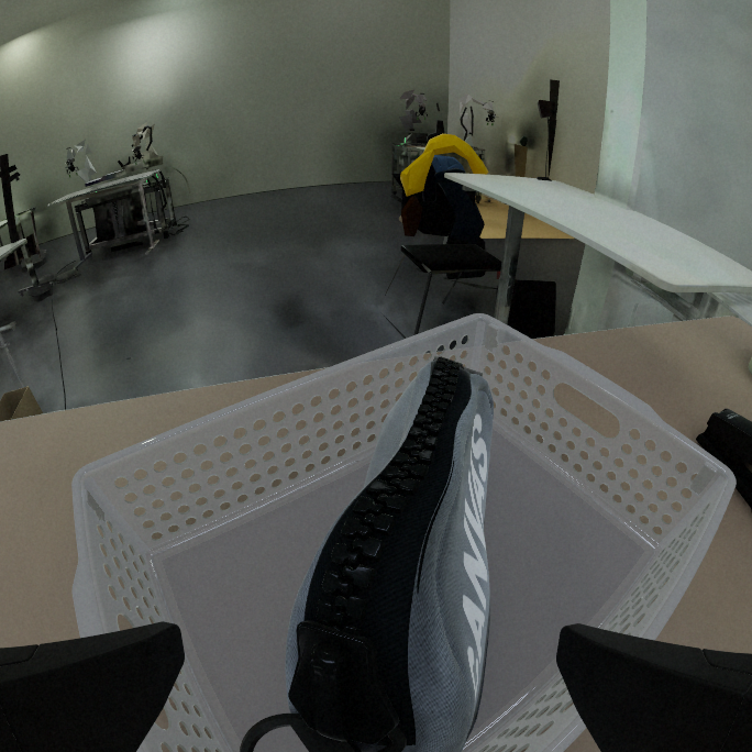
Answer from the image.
1. What is the depth gap between the gripper fingertips and the white basket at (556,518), along the approach direction only, in cm? No need to be exact. Number only.
16
2. Is the spot at (410,737) still farther away than 5 cm along the line the tool tip is pointing? Write 1 for yes and 0 for no.
0
3. Is the TCP nearer the spot at (8,437) or the gray pouch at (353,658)?
gray pouch
4. The gripper should point straight at the spot at (410,737). How far must it move in each in-plane direction, in cm? No need to be exact. Number only. Count right and down as positive.
1, 5
5. Please report the distance between the fingertips and the spot at (11,567). I need it in cm. No need to be exact. Number only.
29
6. Give me the side offset to the white basket, measured from the fingertips. I need it in cm. No need to be exact. Number only. Count right as positive.
12
